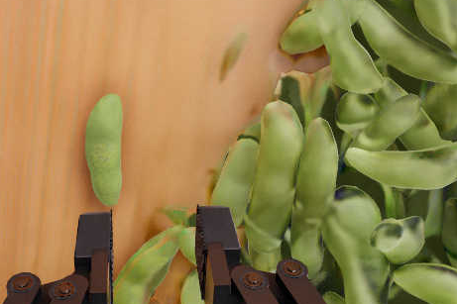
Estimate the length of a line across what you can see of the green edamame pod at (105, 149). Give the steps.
True size: about 1.1 cm
Edges: (85, 149), (120, 149)
Size in the image = 120 - 85 = 35 px
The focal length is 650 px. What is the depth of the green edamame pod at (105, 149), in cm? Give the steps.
Depth = focal length * true size / size in the image = 650 * 1.1 / 35 = 20.4 cm
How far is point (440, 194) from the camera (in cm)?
21.5
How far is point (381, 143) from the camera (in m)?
0.195
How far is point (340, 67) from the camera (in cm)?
19.0
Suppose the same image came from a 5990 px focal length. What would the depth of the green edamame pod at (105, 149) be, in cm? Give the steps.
Depth = focal length * true size / size in the image = 5990 * 1.1 / 35 = 188.3 cm
